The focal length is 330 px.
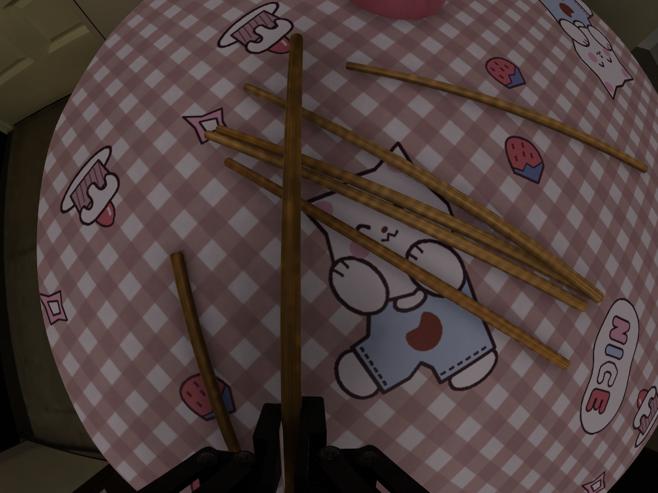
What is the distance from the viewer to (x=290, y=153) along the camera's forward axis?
0.102 m

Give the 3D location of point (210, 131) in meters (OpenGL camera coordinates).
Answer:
(-0.068, 0.066, -0.174)

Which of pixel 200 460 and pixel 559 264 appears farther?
pixel 559 264

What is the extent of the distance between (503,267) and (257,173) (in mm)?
144

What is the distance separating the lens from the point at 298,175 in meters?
0.102

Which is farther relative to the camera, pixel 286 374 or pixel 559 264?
pixel 559 264

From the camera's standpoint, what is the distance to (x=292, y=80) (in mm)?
105

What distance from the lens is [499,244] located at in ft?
0.546

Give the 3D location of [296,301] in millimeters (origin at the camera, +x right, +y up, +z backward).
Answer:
(-10, -16, -98)

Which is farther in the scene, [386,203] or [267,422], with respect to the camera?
[386,203]

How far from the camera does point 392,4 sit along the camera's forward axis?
17.9cm

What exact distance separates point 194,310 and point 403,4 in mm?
231

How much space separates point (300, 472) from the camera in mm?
67

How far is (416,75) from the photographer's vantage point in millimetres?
181

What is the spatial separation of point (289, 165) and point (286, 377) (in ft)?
0.215

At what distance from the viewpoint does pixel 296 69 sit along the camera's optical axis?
0.348 ft

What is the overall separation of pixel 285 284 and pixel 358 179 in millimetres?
90
